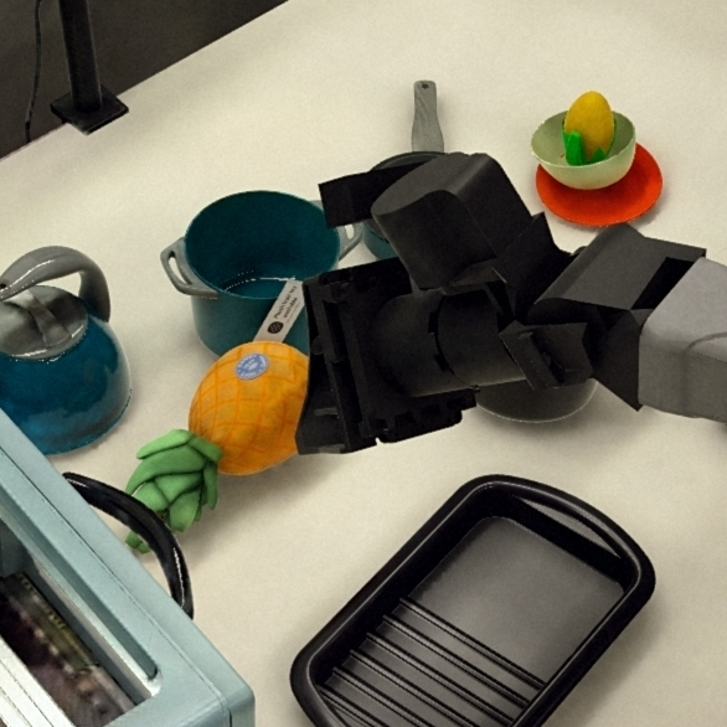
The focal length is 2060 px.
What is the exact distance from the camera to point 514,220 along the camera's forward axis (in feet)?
3.410

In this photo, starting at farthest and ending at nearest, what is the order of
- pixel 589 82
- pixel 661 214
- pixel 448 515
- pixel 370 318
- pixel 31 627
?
pixel 589 82
pixel 661 214
pixel 448 515
pixel 31 627
pixel 370 318

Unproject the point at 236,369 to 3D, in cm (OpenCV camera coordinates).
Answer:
(-8.8, 0.4, 141.5)

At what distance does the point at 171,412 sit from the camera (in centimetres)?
149.2

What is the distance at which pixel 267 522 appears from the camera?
1.426 meters

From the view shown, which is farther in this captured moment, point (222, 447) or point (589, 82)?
point (589, 82)

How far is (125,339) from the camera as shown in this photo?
1540 millimetres

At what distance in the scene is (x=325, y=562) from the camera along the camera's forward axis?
1404 mm

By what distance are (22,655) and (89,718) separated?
0.065 m

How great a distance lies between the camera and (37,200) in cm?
164.0

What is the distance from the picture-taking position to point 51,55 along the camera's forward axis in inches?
93.81

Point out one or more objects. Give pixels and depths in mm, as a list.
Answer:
- oven tray (454, 669): 1344 mm
- kettle (73, 408): 1441 mm
- kitchenware (42, 324): 1429 mm
- yellow toy food (587, 140): 1618 mm

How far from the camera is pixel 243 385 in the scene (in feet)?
4.613

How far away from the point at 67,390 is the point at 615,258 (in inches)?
21.17

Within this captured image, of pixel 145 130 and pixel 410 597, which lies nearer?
pixel 410 597

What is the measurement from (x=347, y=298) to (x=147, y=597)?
199 mm

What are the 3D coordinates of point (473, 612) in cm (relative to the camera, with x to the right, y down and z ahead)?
(7.3, 16.6, 137.6)

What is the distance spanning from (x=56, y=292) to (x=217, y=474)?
0.585 feet
